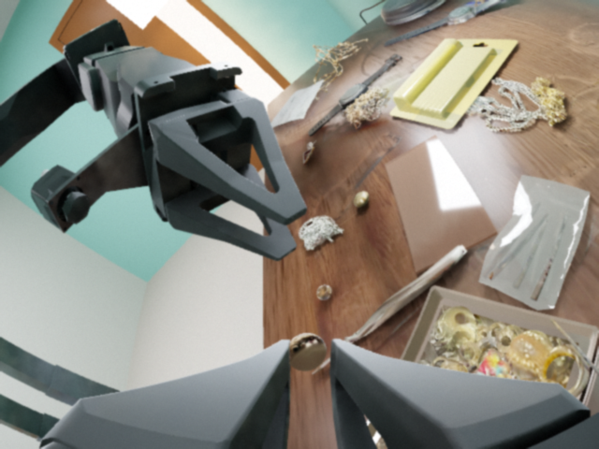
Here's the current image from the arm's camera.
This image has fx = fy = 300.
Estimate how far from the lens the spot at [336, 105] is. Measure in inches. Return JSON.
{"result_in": 14.9}

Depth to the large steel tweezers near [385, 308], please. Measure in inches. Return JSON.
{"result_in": 6.6}

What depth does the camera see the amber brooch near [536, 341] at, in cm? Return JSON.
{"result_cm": 9.2}

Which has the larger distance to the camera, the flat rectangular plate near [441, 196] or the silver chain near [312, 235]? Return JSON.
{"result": "silver chain"}

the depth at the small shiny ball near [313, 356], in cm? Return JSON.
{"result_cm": 8.3}

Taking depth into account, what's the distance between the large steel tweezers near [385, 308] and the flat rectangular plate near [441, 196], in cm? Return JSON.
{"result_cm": 8.4}

